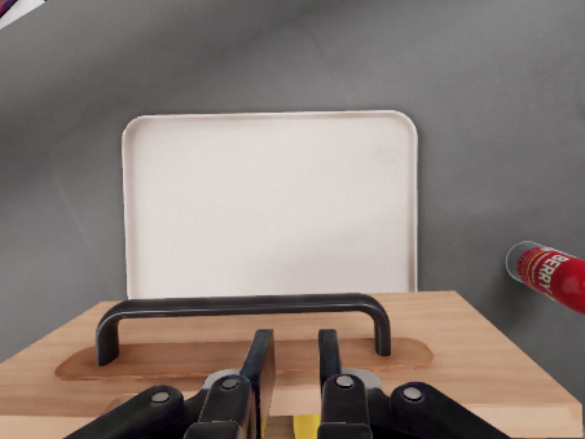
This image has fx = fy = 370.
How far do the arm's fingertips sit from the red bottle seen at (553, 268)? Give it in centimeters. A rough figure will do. 35 centimeters.
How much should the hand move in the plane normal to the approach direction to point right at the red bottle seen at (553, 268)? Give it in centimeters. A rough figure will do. 26 centimeters right and 3 centimeters down.
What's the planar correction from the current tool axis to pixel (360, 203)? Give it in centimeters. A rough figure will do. 7 centimeters right and 3 centimeters up.
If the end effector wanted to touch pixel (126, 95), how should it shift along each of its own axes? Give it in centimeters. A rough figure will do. 24 centimeters left, 17 centimeters up and 33 centimeters forward.
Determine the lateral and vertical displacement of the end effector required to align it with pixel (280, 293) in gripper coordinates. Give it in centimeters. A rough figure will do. 4 centimeters left and 9 centimeters down.
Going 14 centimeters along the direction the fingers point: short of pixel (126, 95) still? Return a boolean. True
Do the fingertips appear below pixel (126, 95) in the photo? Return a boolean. True.
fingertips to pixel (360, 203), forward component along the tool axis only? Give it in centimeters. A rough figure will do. 33 centimeters.
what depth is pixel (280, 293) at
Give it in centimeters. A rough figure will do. 49 centimeters.
